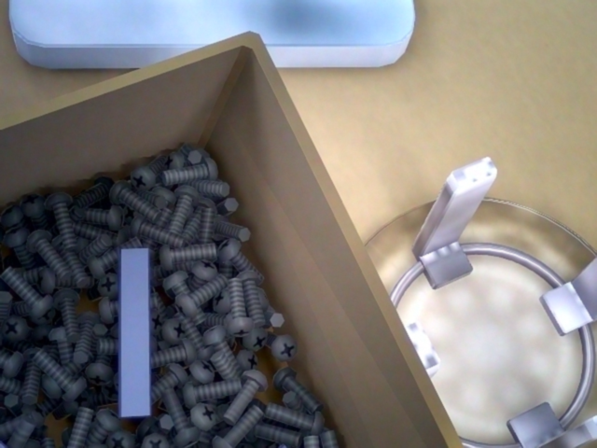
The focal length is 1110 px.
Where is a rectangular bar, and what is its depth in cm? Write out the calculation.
Position in the image: (131, 370)
Opposite edges: (134, 248), (134, 417)
Apparent size = 417 - 248 = 169 px
Real size ≈ 5.1 cm
Depth = focal length · real size / apparent size = 1110 · 5.1 / 169 = 33.5 cm
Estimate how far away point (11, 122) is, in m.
0.276
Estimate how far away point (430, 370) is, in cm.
31.1
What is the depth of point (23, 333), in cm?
33.4
